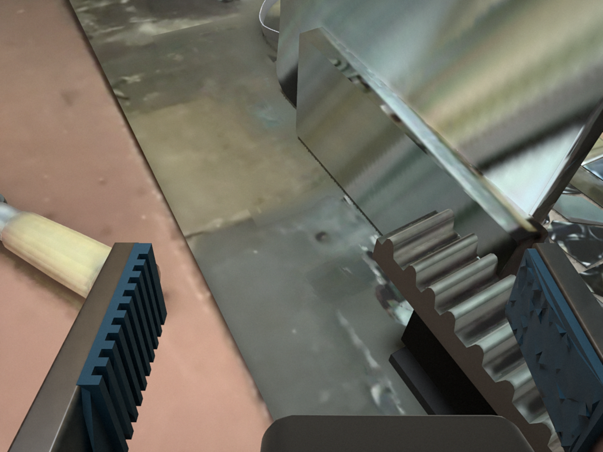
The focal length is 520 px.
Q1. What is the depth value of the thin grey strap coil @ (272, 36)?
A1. 0.552 metres

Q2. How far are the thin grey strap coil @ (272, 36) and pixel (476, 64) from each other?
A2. 0.318 metres

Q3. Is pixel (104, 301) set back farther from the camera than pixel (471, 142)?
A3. No

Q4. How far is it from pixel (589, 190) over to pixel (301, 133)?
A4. 0.255 metres

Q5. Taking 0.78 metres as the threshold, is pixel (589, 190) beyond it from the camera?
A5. No

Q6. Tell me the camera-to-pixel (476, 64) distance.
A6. 0.283 metres

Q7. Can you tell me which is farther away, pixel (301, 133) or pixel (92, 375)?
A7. Pixel (301, 133)

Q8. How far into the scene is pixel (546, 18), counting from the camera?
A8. 0.235 metres

